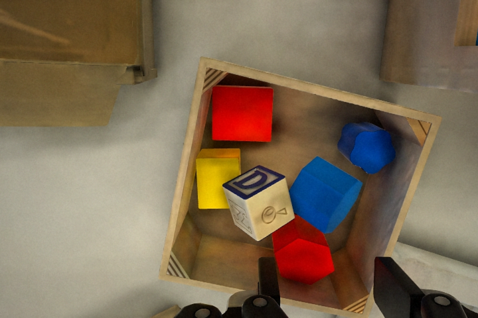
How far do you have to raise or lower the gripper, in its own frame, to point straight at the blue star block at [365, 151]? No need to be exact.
Shift 5 centimeters up.

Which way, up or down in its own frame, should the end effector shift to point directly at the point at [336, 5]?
Move up.

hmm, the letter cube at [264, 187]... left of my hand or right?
Hmm, left.

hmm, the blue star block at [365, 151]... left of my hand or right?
Hmm, right.

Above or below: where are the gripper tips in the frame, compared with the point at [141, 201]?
The gripper tips appear below the point at [141, 201] in the frame.

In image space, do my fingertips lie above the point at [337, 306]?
Yes.

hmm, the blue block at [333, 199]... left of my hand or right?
Hmm, right.

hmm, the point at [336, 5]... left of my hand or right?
Hmm, right.

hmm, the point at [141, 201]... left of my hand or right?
Hmm, left.

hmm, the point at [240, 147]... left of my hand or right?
Hmm, left.

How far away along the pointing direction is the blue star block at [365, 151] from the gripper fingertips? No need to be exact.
Something like 6 centimeters.

